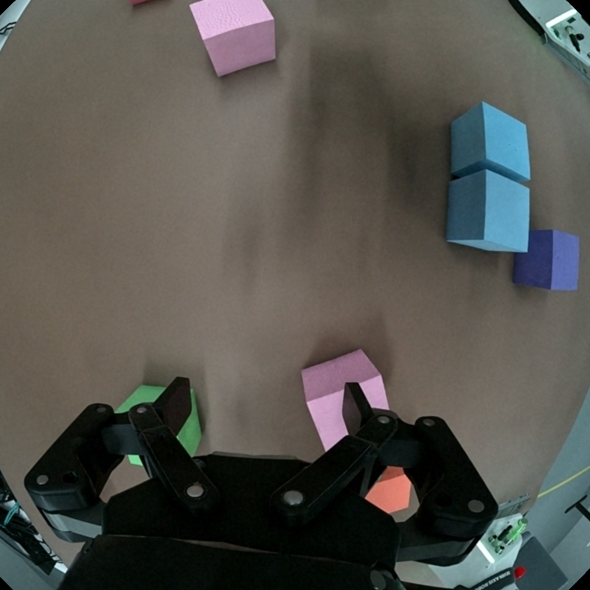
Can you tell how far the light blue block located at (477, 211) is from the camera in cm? Approximately 19.1 cm
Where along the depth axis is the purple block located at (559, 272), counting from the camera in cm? Approximately 19.2 cm
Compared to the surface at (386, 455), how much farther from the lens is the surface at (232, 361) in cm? Approximately 15.4 cm
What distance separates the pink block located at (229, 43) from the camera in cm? Approximately 16.4 cm
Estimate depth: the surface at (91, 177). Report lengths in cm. Approximately 21.6 cm
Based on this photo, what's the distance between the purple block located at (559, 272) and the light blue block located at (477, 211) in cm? Approximately 12.5 cm
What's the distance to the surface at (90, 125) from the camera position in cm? Approximately 20.5 cm
